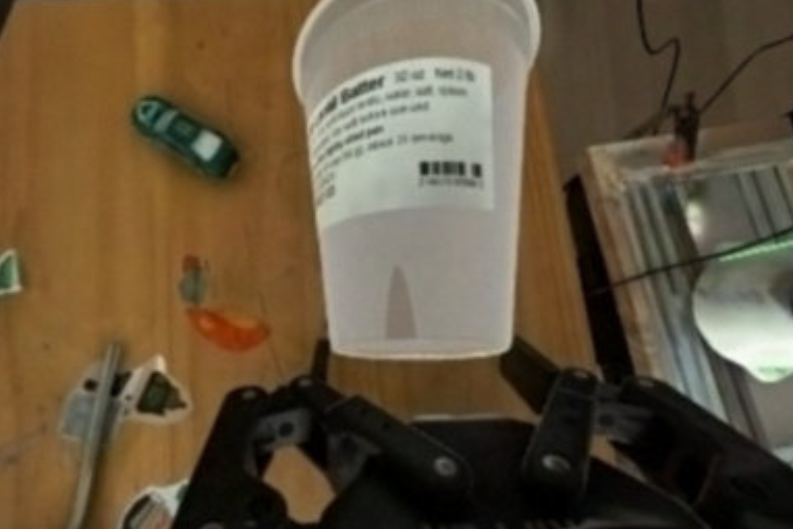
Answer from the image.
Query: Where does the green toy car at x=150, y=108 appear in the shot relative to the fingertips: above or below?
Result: above
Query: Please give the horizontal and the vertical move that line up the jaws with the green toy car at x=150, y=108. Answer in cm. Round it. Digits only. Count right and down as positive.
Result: -16, -13
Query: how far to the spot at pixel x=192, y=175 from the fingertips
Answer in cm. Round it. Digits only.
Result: 18
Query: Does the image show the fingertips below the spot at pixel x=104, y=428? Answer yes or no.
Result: no
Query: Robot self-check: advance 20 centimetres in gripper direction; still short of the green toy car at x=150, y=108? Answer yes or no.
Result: no
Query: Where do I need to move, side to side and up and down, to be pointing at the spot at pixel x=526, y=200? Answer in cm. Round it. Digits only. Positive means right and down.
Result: 9, -7
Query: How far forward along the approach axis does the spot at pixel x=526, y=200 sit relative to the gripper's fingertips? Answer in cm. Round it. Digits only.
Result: 7
